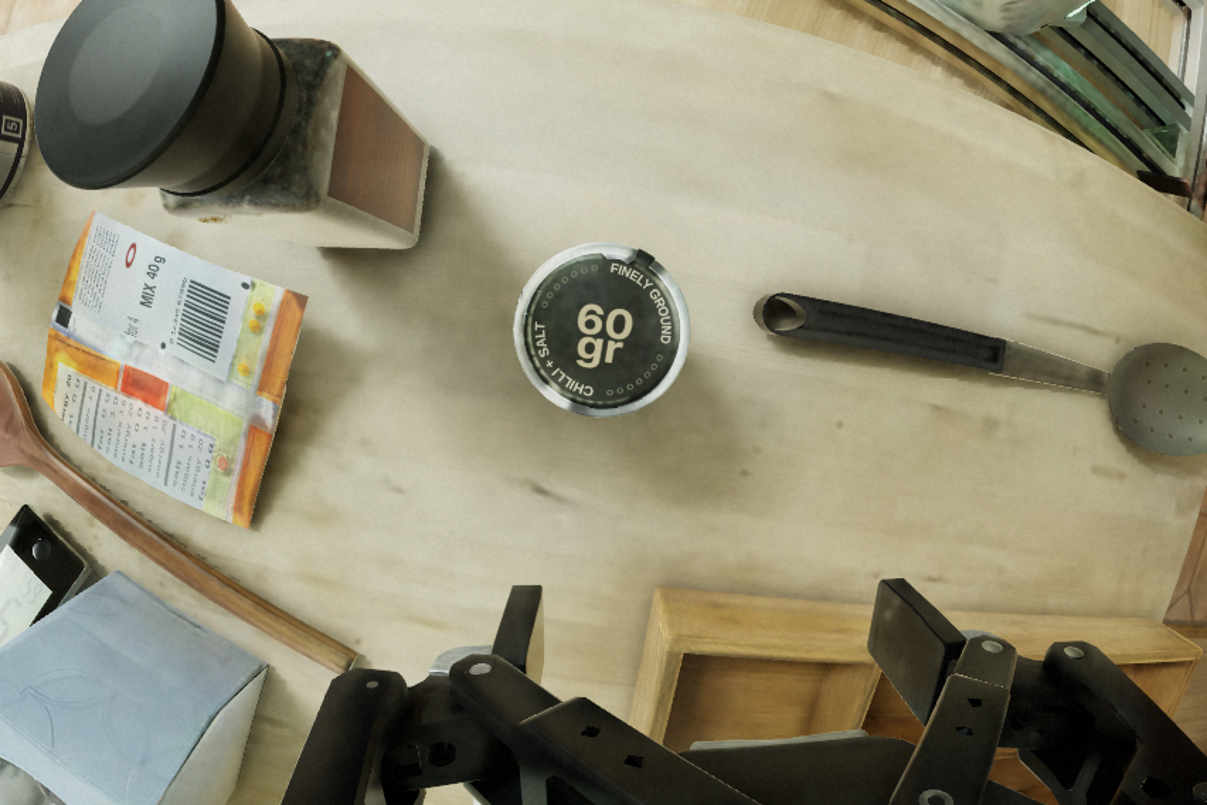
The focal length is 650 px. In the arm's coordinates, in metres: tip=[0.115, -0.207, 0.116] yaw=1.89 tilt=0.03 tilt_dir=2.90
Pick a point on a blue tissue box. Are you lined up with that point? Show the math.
Blue tissue box: at (78, 685)
Spot straight below the gripper: (654, 478)
Error right in the picture ≈ -0.259 m
Error up in the picture ≈ -0.072 m
Picture right, in the arm's axes = (cos(yaw), sin(yaw)) = (cos(1.89), sin(1.89)) = (-0.314, 0.949)
Picture up, in the arm's axes = (-sin(yaw), cos(yaw)) = (-0.949, -0.314)
Move = error right × picture right + error up × picture up = -0.259 × (-0.314, 0.949) + (-0.072) × (-0.949, -0.314) = (0.150, -0.223) m
Goal = tip + move = (0.115, -0.207) + (0.150, -0.223) = (0.265, -0.430) m
Length of the move = √(0.150² + (-0.223)²) = 0.269 m
Lined up (within 0.02 m)? 0.269 ≥ 0.02, so no
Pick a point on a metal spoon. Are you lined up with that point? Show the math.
Metal spoon: at (1189, 418)
Spot straight below the gripper: (654, 478)
Error right in the picture ≈ 0.319 m
Error up in the picture ≈ 0.042 m
Picture right, in the arm's axes = (cos(yaw), sin(yaw)) = (cos(1.89), sin(1.89)) = (-0.314, 0.949)
Picture up, in the arm's axes = (-sin(yaw), cos(yaw)) = (-0.949, -0.314)
Move = error right × picture right + error up × picture up = 0.319 × (-0.314, 0.949) + 0.042 × (-0.949, -0.314) = (-0.140, 0.290) m
Goal = tip + move = (0.115, -0.207) + (-0.140, 0.290) = (-0.025, 0.083) m
Length of the move = √((-0.140)² + 0.290²) = 0.322 m
Lined up (within 0.02 m)? 0.322 ≥ 0.02, so no
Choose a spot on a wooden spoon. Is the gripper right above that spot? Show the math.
Wooden spoon: at (4, 415)
Spot straight below the gripper: (654, 478)
Error right in the picture ≈ -0.373 m
Error up in the picture ≈ 0.038 m
Picture right, in the arm's axes = (cos(yaw), sin(yaw)) = (cos(1.89), sin(1.89)) = (-0.314, 0.949)
Picture up, in the arm's axes = (-sin(yaw), cos(yaw)) = (-0.949, -0.314)
Move = error right × picture right + error up × picture up = -0.373 × (-0.314, 0.949) + 0.038 × (-0.949, -0.314) = (0.081, -0.366) m
Goal = tip + move = (0.115, -0.207) + (0.081, -0.366) = (0.196, -0.573) m
Length of the move = √(0.081² + (-0.366)²) = 0.375 m
Lined up (within 0.02 m)? 0.375 ≥ 0.02, so no
